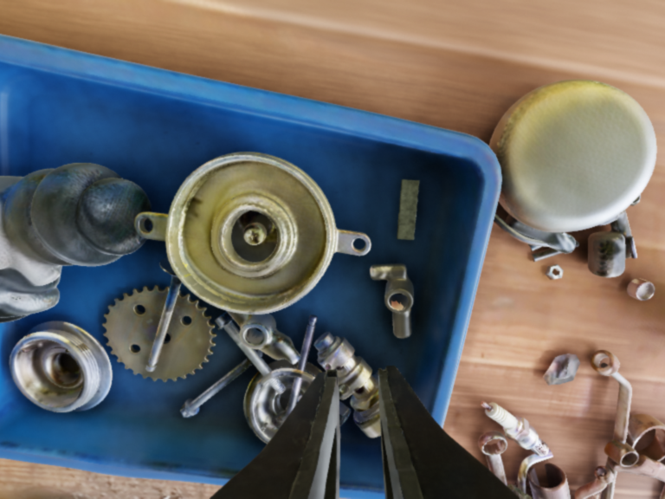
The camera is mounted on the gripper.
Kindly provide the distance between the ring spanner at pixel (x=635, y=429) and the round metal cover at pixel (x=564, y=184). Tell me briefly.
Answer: Estimated: 17.2 centimetres.
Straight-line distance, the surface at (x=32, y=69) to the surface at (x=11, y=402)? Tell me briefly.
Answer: Around 16.9 centimetres, point to point.
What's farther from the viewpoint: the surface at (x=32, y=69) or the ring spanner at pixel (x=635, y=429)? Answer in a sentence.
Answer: The ring spanner at pixel (x=635, y=429) is further.
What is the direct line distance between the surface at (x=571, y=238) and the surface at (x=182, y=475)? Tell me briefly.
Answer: Approximately 23.0 centimetres.
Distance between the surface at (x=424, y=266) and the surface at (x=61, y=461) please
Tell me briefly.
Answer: Around 20.4 centimetres, point to point.
